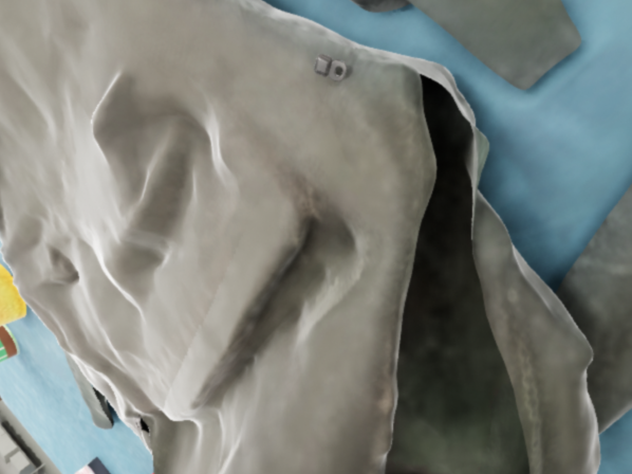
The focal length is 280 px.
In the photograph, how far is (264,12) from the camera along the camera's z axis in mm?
101

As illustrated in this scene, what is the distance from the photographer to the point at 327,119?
93mm

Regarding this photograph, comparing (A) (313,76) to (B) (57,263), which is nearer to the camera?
(A) (313,76)

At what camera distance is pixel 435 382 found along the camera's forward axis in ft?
0.48

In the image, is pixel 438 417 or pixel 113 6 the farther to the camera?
pixel 438 417

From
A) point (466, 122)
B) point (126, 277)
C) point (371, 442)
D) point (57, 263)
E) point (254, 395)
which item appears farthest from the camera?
point (57, 263)

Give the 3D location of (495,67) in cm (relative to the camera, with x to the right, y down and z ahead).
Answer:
(5.9, -5.6, 10.8)

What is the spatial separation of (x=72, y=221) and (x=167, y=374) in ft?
0.45

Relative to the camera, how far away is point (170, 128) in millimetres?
132

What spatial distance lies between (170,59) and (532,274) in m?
0.16

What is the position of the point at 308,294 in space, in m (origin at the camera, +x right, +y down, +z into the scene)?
(-0.005, 0.026, 0.121)

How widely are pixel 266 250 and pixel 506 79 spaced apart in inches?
3.97

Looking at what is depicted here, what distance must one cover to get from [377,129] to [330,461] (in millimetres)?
106

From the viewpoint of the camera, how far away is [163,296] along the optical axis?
165 millimetres

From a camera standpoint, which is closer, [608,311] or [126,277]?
[608,311]

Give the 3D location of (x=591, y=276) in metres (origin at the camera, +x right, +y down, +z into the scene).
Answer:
(0.098, 0.015, 0.112)

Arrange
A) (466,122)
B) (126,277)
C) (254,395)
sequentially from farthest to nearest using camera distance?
(126,277) > (254,395) > (466,122)

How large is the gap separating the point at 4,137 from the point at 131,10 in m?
0.17

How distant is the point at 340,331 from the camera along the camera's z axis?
0.09 meters

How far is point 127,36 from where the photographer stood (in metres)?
0.12

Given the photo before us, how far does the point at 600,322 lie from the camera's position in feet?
0.36

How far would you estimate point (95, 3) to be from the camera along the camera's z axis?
12.0 cm

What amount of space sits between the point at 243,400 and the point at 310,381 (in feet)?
0.24
